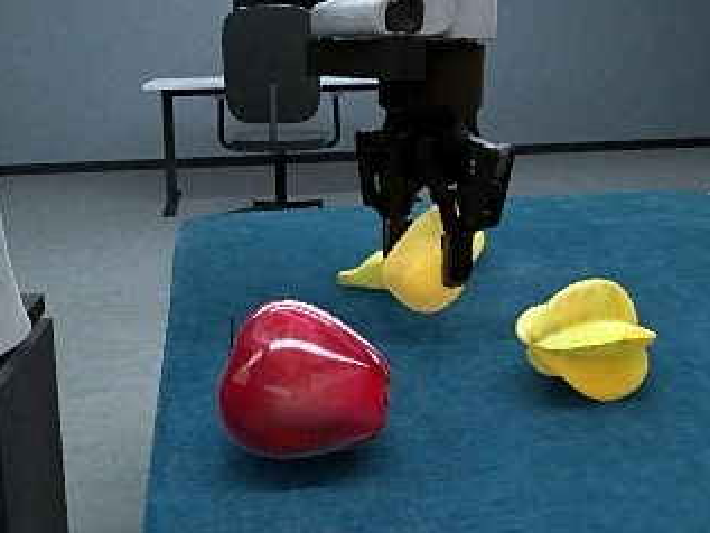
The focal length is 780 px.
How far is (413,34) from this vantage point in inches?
19.07

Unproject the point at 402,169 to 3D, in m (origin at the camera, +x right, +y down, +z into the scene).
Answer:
(0.034, -0.072, 0.568)

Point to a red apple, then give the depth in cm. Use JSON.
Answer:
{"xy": [294, 352], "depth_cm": 38.7}

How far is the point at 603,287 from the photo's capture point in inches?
19.20

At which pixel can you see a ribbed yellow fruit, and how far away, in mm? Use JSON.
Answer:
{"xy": [596, 330], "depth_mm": 468}

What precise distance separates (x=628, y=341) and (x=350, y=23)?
249 millimetres

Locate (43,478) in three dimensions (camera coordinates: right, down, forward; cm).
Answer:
(-23.8, 15.8, 61.5)

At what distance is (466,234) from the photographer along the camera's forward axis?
544 millimetres

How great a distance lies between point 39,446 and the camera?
60.3cm

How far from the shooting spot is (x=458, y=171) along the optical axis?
0.55 metres

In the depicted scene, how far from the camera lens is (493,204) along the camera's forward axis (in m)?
0.54

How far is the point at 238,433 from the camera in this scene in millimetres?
393

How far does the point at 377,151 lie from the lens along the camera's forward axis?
23.50 inches
